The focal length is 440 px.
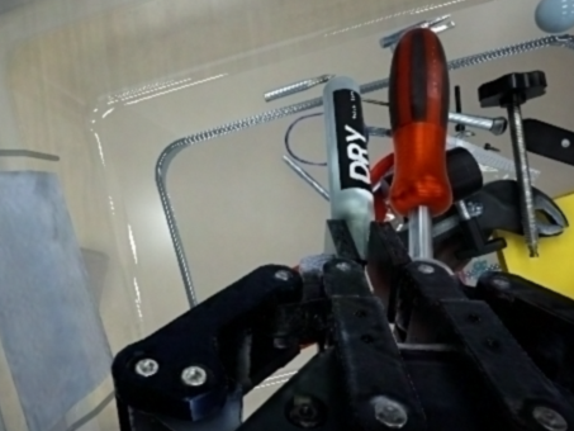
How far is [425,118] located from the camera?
0.23m

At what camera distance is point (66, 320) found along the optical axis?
0.602 feet

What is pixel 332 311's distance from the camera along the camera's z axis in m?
0.10

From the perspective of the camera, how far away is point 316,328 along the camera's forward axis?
4.98 inches

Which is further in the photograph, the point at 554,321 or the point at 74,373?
the point at 74,373

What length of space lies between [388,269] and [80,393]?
14.1 centimetres

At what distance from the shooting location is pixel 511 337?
0.10 metres

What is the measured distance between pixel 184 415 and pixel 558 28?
29.3 centimetres

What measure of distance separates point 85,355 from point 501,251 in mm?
237

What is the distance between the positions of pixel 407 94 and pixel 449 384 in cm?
17.8

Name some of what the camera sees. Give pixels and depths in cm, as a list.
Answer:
- red-black screwdriver (412,193): 21.2 cm
- steel hex key (284,159): 26.8 cm
- long thumb screw (511,99): 25.8 cm
- pale blue ball (554,10): 26.1 cm

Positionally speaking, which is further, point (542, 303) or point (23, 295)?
point (23, 295)

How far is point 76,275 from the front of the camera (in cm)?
20.0

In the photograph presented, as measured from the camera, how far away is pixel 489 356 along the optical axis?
8.9 cm

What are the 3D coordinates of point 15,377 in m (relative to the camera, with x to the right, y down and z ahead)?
(-0.097, 0.058, 0.147)

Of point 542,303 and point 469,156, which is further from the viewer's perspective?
point 469,156

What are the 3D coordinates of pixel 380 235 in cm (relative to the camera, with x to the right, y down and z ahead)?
(3.3, 0.7, 15.8)

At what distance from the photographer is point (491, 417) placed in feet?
0.27
